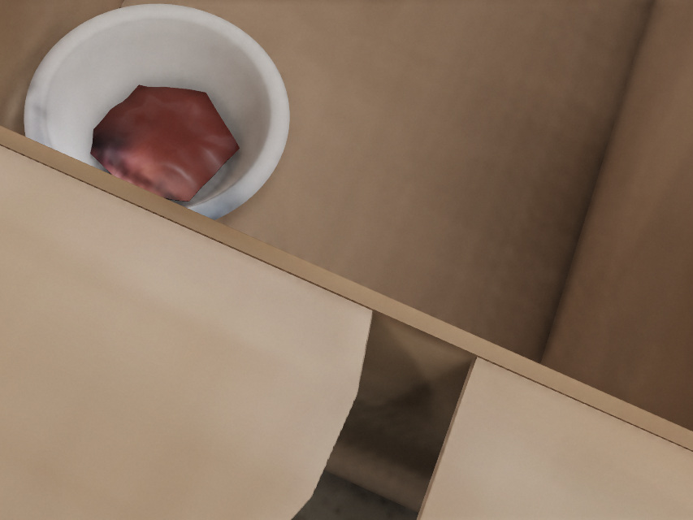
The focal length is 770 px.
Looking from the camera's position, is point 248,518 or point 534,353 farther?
point 534,353

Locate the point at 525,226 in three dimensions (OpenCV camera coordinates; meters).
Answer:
(0.108, -0.020, 0.468)

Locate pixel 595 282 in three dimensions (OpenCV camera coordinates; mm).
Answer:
(129, 12, 405)

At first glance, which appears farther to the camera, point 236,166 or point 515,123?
point 515,123

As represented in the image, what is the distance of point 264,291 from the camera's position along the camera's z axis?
152 millimetres

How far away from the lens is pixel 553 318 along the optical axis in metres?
0.450

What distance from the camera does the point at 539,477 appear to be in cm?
14.9

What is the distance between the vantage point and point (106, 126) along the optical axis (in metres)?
0.437

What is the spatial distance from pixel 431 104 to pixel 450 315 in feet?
0.453

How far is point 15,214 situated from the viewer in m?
0.151

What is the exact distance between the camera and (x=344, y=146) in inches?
18.49

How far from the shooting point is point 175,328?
0.490 feet

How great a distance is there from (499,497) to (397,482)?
199 mm

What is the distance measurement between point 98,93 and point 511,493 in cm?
36.6

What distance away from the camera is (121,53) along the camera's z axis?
0.435 meters

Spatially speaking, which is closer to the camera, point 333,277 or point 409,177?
point 333,277

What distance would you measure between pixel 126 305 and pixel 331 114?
343 mm

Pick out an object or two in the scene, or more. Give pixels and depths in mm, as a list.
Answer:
- small red bag [136,142]: 429 mm
